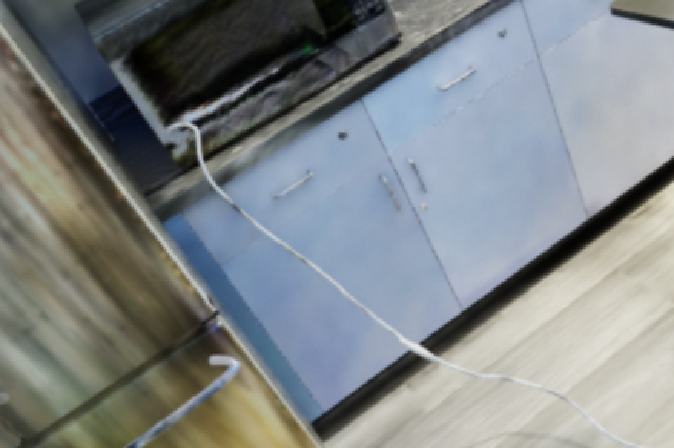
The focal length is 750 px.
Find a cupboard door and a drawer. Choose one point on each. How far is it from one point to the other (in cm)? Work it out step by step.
Cupboard door: at (472, 177), depth ≈ 200.3 cm
Drawer: at (313, 178), depth ≈ 177.7 cm
Offset across the image ≈ 39.2 cm
Depth offset = 200.3 - 177.7 = 22.6 cm
Straight-line distance = √(offset across the image² + depth offset²) = √(39.2² + 22.6²) = 45.2 cm
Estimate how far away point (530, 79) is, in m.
1.972
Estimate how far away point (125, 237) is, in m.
1.368
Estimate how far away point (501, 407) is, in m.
1.977
